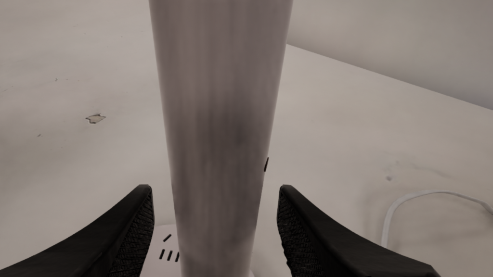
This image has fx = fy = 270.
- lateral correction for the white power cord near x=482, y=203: 27.6 cm right.
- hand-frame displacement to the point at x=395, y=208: 17.0 cm right, 8.8 cm down, 9.9 cm forward.
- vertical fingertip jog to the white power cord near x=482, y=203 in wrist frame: 9.7 cm down.
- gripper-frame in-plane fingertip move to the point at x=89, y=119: 18.1 cm left, 4.4 cm down.
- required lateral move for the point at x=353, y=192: Right.
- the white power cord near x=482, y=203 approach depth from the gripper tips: 10.8 cm.
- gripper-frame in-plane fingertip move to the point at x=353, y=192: 15.8 cm right, 10.6 cm down.
